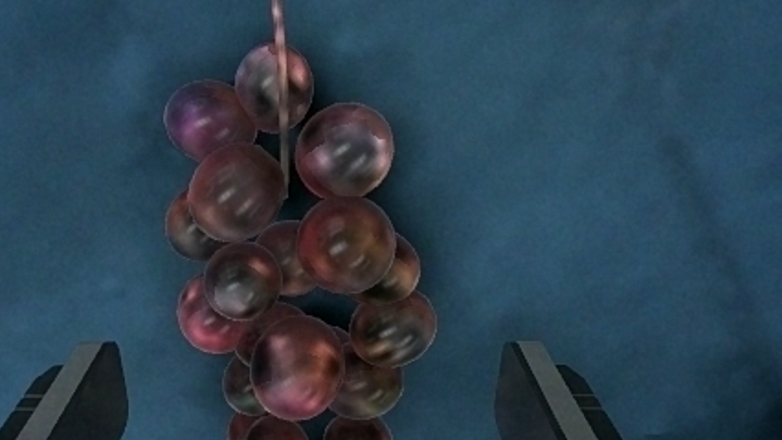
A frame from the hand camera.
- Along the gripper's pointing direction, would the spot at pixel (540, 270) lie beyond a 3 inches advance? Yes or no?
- No
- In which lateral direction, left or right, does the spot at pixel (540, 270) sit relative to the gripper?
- Right
